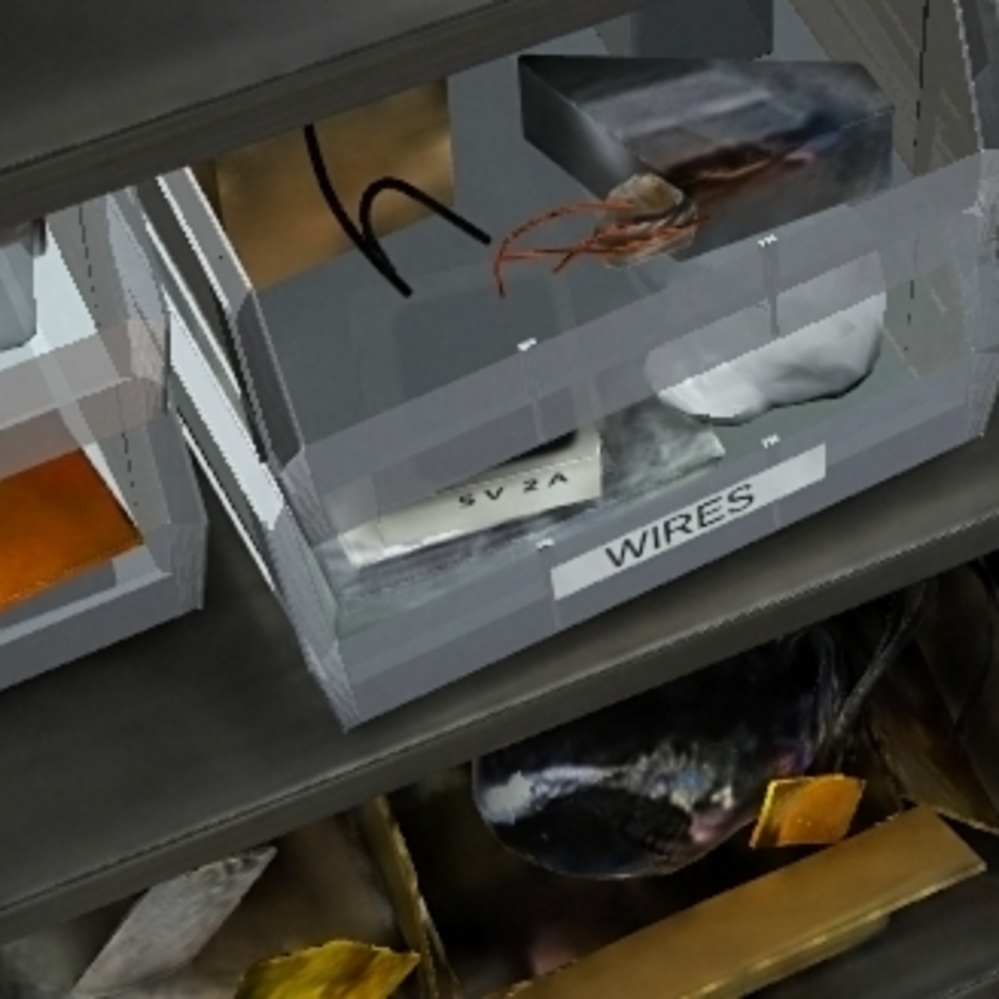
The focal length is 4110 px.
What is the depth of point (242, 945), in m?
1.735
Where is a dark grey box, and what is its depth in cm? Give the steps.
Pixel: (720, 132)
Endpoints: (548, 155), (892, 164)
Apparent size = √((892 - 548)² + (164 - 155)²) = 344 px
Actual size ≈ 12.3 cm
Depth = focal length · actual size / apparent size = 4110 · 12.3 / 344 = 147.0 cm
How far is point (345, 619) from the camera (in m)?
1.468
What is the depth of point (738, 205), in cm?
144.1
